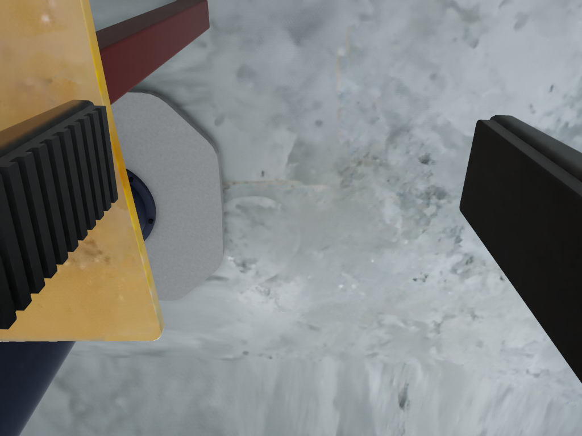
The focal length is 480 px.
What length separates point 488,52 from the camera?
0.88m

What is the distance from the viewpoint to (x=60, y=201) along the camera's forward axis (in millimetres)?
80

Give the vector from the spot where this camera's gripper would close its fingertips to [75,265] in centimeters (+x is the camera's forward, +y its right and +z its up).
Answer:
(11.0, -9.9, -4.0)

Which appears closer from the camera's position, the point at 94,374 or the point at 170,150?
the point at 170,150

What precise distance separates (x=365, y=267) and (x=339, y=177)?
238mm

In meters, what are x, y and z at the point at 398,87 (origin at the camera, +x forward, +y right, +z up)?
(0.918, 0.203, 0.247)

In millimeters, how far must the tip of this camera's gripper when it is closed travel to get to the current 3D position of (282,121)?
863

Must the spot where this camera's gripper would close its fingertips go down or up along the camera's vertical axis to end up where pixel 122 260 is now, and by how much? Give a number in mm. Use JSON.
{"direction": "down", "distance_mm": 37}

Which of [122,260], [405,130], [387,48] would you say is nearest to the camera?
[122,260]

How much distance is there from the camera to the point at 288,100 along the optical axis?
93.7cm

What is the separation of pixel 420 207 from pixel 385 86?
277 mm

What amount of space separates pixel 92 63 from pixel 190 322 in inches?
43.45

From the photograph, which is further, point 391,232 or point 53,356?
point 391,232

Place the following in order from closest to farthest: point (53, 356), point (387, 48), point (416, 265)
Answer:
point (53, 356) < point (387, 48) < point (416, 265)

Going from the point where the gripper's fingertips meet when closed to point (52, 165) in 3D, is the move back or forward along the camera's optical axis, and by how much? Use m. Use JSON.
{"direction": "back", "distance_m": 0.035}

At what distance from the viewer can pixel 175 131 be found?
943mm

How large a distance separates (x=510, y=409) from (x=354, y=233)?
0.72 metres

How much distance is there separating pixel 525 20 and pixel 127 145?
2.537ft

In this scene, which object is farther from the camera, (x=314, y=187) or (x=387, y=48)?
(x=314, y=187)

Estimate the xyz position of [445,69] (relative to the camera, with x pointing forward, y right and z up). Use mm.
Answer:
(899, 287, 276)

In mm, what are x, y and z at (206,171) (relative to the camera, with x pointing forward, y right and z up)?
(981, -171, 95)

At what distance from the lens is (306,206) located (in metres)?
1.05

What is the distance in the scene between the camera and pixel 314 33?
87.5cm

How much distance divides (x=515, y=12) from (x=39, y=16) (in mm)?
880

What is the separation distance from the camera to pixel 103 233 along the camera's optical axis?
21.4 cm

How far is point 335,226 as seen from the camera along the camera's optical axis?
3.509 ft

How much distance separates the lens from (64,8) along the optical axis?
0.555 feet
